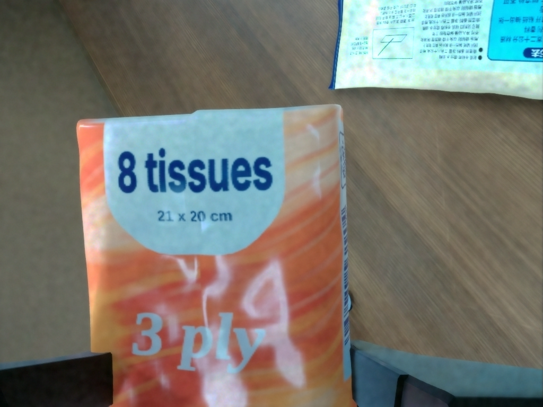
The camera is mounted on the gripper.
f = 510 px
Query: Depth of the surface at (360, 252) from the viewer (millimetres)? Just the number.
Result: 391
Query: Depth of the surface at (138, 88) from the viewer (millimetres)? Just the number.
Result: 634
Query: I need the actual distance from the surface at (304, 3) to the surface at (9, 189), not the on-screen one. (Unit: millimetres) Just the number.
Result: 350
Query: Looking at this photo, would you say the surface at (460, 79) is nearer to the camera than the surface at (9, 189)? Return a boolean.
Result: True
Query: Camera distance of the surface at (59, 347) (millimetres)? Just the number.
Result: 428
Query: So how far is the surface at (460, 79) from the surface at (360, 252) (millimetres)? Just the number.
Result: 154
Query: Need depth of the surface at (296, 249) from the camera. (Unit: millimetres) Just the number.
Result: 88
